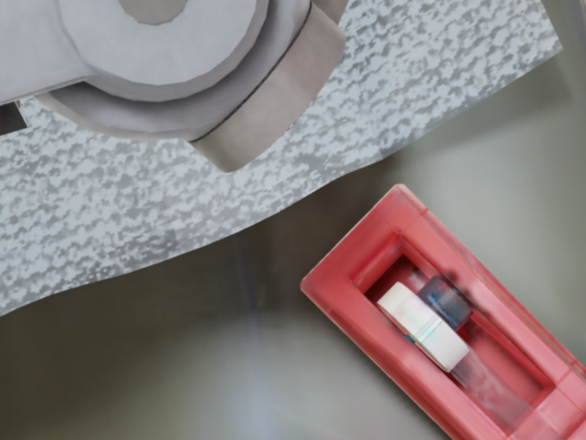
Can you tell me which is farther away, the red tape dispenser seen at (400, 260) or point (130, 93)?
The red tape dispenser seen at (400, 260)
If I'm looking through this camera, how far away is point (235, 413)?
Approximately 51.1 cm
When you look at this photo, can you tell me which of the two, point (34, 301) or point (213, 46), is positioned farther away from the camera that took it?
Point (34, 301)
